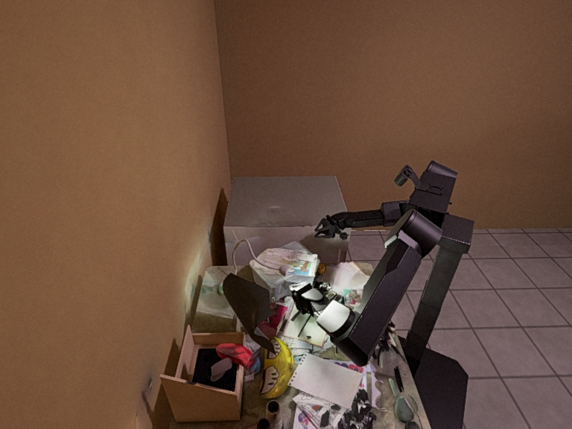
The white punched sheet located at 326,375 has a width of 12.8 centimeters.
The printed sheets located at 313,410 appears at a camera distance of 102.6 centimeters.
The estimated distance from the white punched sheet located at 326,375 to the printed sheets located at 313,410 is 11.9 centimeters.
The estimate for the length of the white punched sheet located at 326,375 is 20.6 centimeters.
